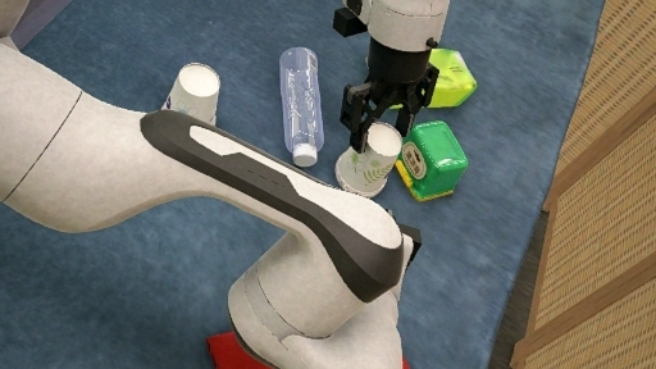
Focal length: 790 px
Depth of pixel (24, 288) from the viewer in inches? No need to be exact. 35 in.
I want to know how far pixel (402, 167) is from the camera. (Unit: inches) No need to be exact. 44 in.
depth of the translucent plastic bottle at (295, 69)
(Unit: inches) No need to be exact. 44 in.
